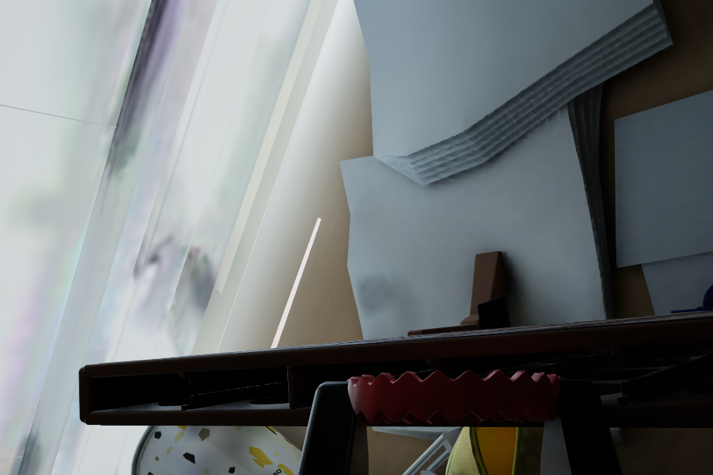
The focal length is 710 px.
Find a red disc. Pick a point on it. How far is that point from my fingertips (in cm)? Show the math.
Where the fingertips would meet: pixel (454, 422), depth ≈ 11.1 cm
Red disc: pixel (387, 402), depth ≈ 9.4 cm
Ahead = object depth − fingertip depth = 9.4 − 11.1 = -1.7 cm
Right of the fingertips ≈ -0.9 cm
Down from the fingertips ≈ -0.7 cm
Total distance = √(ahead² + right² + down²) = √((-1.7)² + (-0.9)² + (-0.7)²) = 2.0 cm
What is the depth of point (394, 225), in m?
0.436
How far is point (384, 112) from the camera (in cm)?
43.6
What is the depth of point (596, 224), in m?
0.361
